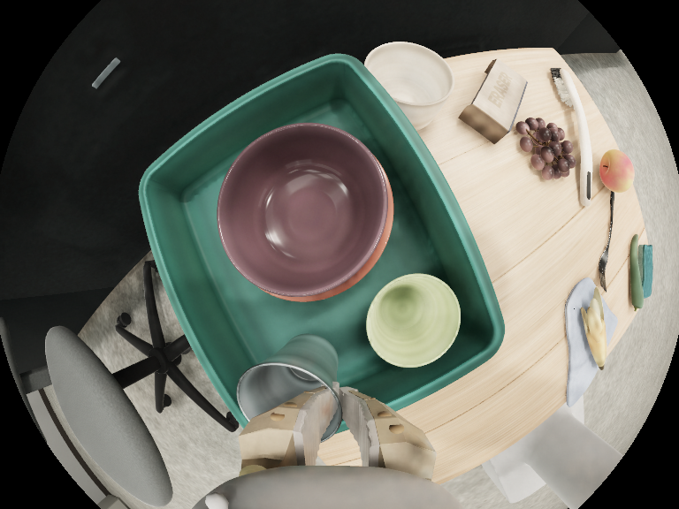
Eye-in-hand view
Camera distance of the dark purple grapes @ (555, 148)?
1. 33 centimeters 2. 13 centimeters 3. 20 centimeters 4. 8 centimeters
3
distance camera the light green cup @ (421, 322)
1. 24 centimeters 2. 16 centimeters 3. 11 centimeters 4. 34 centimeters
1
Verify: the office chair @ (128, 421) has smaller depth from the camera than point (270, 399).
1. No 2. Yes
1
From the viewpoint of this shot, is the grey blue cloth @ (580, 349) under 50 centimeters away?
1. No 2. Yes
2
